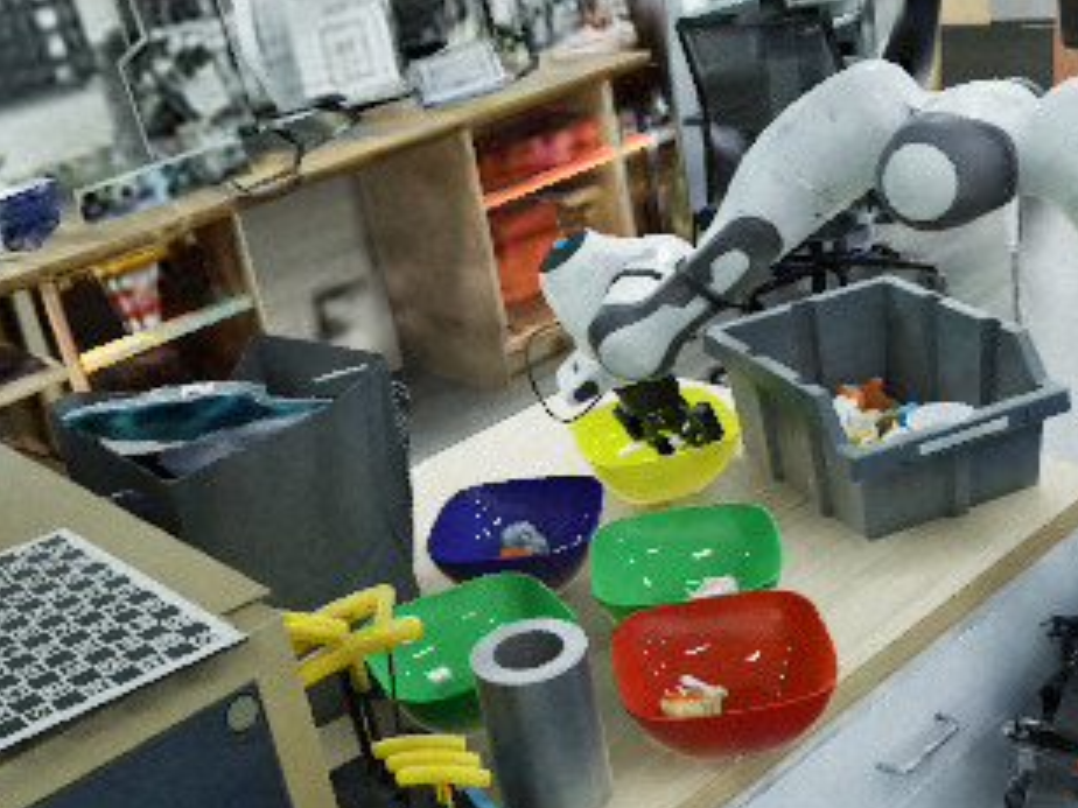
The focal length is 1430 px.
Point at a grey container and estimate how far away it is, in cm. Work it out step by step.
Pixel: (789, 348)
Opposite edges: (742, 449), (1040, 360)
Size in the image = √((1040 − 742)² + (449 − 360)²) = 311 px
True size ≈ 38.1 cm
Distance from the camera = focal length × true size ÷ size in the image = 1430 × 38.1 ÷ 311 = 175.2 cm
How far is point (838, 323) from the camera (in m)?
1.839
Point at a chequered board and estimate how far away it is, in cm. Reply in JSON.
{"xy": [61, 606], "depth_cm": 104.1}
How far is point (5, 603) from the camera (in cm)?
105.9
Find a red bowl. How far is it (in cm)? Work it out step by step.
Pixel: (768, 638)
Opposite edges: (620, 697), (836, 653)
Size in the image = √((836 − 620)² + (697 − 653)²) = 220 px
True size ≈ 19.9 cm
Distance from the camera = focal length × true size ÷ size in the image = 1430 × 19.9 ÷ 220 = 129.3 cm
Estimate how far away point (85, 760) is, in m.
0.929
